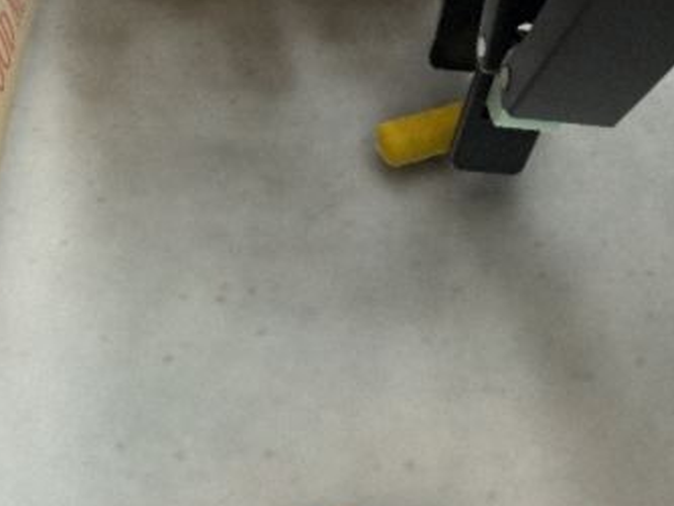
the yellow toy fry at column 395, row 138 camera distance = 8.4 inches
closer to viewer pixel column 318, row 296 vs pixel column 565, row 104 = pixel column 565, row 104
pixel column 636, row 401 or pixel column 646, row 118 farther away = pixel column 646, row 118
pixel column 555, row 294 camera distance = 7.5 inches
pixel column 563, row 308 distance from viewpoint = 7.4 inches
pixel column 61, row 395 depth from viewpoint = 7.0 inches
